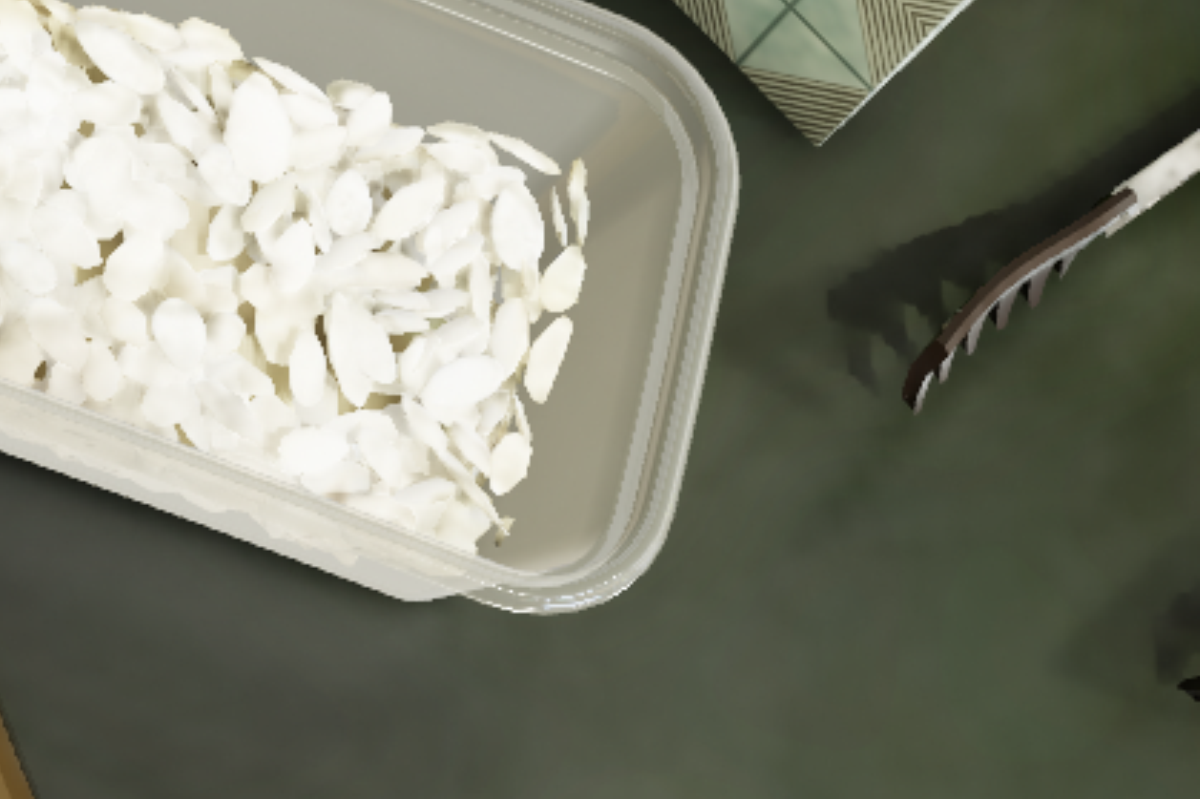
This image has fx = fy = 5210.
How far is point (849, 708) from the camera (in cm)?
116.1
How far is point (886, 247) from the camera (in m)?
1.212
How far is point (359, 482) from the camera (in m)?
1.121
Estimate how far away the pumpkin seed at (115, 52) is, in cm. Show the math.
Real size ~ 2.2 cm
Opposite edges: (83, 20), (154, 91)
Apparent size = sqrt((154 - 83)**2 + (91 - 20)**2) = 100 px
Distance from the camera = focal length * real size / apparent size = 5210 * 2.2 / 100 = 114.6 cm
